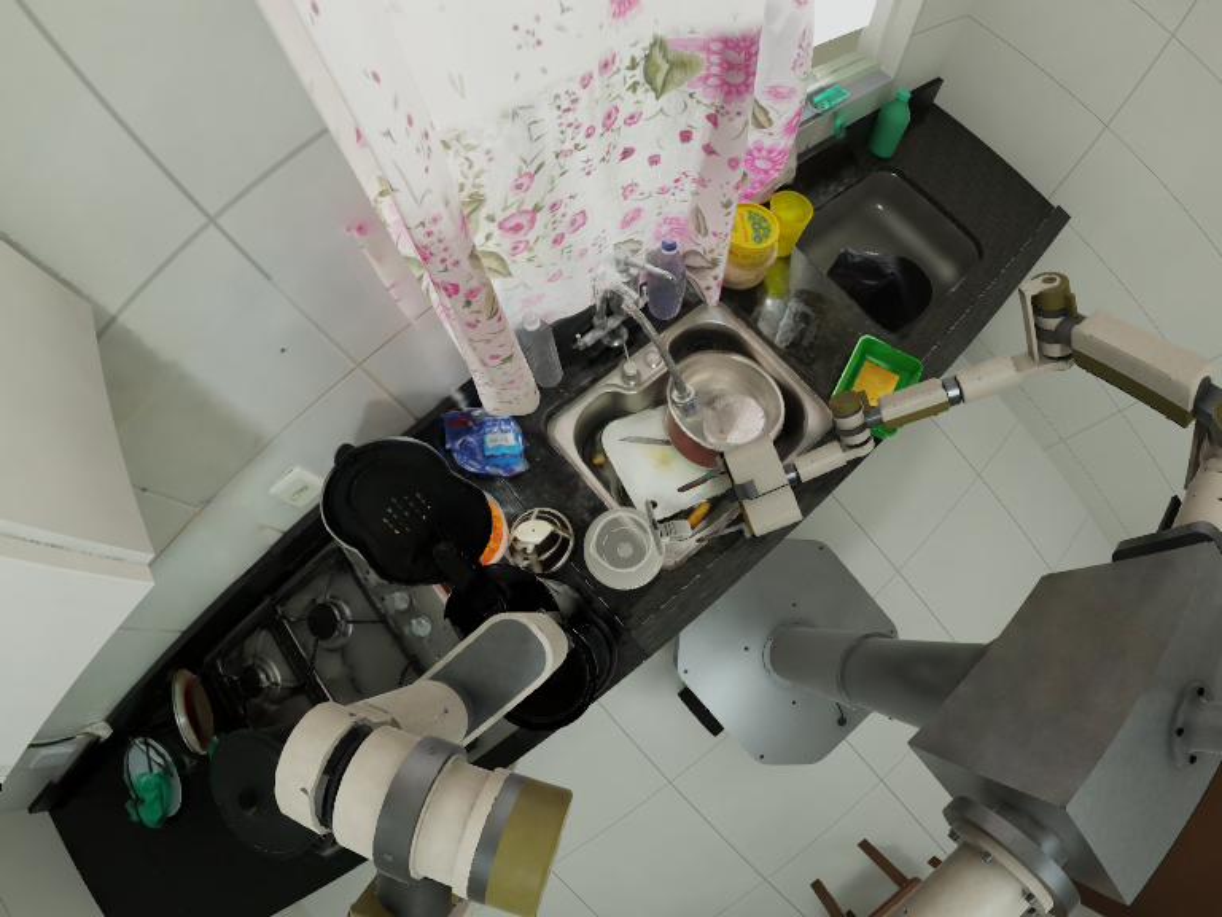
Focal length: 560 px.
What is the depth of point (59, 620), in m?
0.226
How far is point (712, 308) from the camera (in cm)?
122.2
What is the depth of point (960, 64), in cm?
117.8
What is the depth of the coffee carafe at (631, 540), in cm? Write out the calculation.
Actual size: about 14.1 cm
Endpoints: (601, 514), (660, 566)
Apparent size = sqrt((660 - 601)^2 + (566 - 514)^2) = 79 px
Depth = focal length * actual size / apparent size = 560 * 14.1 / 79 = 99.9 cm
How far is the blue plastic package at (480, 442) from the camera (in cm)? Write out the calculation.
Actual size: about 16.2 cm
Endpoints: (445, 442), (526, 442)
Apparent size = 526 - 445 = 81 px
Depth = focal length * actual size / apparent size = 560 * 16.2 / 81 = 112.0 cm
